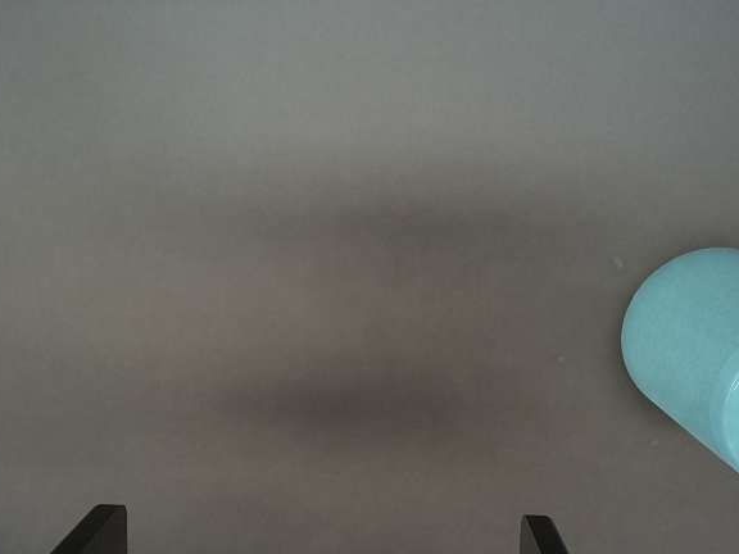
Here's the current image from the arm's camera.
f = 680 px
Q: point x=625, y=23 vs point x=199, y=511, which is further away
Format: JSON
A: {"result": "point x=199, y=511"}
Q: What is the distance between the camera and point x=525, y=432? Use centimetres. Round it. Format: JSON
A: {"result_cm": 29}
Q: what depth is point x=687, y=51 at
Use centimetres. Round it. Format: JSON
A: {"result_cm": 25}
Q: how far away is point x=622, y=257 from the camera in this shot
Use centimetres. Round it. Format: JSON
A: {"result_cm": 27}
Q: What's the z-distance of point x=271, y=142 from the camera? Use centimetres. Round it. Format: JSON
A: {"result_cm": 27}
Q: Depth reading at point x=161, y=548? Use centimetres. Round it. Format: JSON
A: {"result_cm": 32}
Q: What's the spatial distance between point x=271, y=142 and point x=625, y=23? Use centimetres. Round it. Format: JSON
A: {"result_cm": 14}
